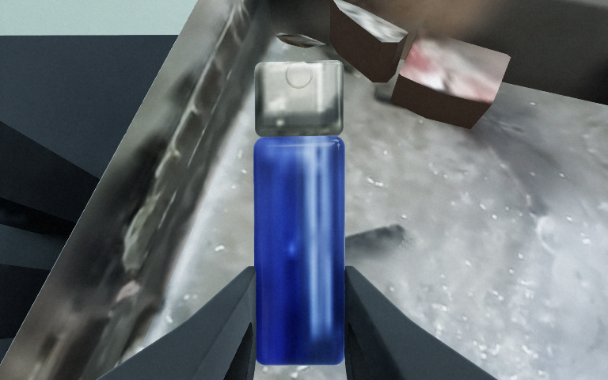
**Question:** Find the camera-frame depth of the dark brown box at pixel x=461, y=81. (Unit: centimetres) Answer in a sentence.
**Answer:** In camera coordinates, the dark brown box at pixel x=461, y=81 has a depth of 17 centimeters.

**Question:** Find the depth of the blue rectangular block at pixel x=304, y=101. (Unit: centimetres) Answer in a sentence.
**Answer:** In camera coordinates, the blue rectangular block at pixel x=304, y=101 has a depth of 8 centimeters.

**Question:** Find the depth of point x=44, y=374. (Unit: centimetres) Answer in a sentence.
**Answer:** In camera coordinates, point x=44, y=374 has a depth of 12 centimeters.

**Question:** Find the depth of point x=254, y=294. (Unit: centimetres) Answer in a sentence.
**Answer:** In camera coordinates, point x=254, y=294 has a depth of 8 centimeters.

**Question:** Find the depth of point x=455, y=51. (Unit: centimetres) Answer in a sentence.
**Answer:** In camera coordinates, point x=455, y=51 has a depth of 18 centimeters.

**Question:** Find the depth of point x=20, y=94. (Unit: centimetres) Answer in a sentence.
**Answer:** In camera coordinates, point x=20, y=94 has a depth of 42 centimeters.

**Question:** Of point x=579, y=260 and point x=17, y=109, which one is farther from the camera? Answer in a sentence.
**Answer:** Between point x=579, y=260 and point x=17, y=109, the one that lies farther from the camera is point x=17, y=109.

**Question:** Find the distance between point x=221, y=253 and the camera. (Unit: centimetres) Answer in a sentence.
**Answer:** Point x=221, y=253 appears at a camera distance of 18 centimeters.

